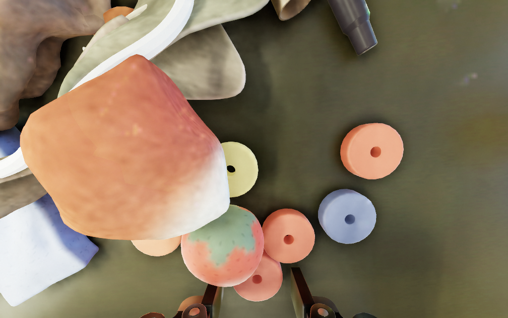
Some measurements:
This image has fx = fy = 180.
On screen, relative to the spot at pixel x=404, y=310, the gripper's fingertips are higher.
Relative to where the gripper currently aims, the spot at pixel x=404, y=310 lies 12.0 centimeters right and 3.2 centimeters down.
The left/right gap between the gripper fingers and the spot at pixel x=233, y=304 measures 1.9 centimeters left.
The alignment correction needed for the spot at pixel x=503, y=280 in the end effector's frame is 19.6 centimeters right and 0.6 centimeters down.
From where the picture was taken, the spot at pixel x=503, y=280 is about 14.4 centimeters away.
